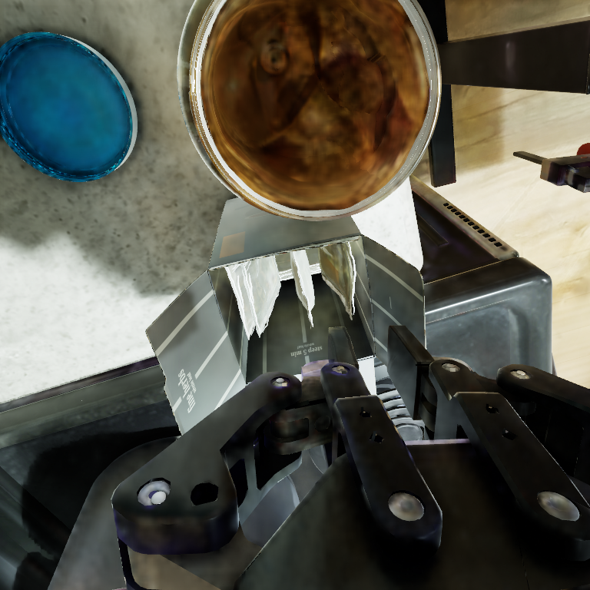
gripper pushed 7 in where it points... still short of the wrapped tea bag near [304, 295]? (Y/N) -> N
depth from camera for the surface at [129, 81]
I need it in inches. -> 11.2 in
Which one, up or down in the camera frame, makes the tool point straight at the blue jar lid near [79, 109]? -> Up
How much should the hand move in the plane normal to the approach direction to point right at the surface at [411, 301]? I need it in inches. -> Right by 1.0 in; up by 0.5 in
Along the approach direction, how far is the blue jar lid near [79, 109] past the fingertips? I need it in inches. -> 6.5 in
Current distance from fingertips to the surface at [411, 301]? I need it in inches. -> 1.4 in
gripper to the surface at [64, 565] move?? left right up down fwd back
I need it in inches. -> Left by 8.0 in; down by 8.4 in; forward by 3.2 in
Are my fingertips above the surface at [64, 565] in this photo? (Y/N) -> Y
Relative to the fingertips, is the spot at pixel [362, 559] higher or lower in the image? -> Lower
